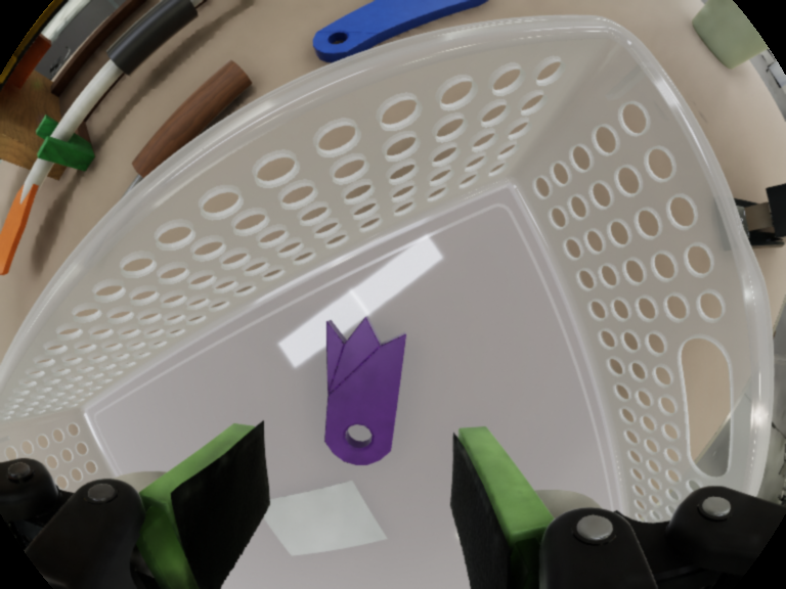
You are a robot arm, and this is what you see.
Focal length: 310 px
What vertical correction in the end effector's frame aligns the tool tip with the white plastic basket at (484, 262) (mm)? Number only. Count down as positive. -54
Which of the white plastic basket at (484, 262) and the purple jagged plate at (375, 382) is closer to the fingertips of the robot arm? purple jagged plate
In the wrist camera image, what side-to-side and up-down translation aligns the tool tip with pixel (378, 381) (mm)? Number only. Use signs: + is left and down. (-4, -13)
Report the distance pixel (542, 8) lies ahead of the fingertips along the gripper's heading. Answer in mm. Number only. 40
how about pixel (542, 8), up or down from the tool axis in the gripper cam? up
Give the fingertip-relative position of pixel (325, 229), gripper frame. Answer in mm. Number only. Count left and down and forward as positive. (16, -67, 41)
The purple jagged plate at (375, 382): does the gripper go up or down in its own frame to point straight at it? up
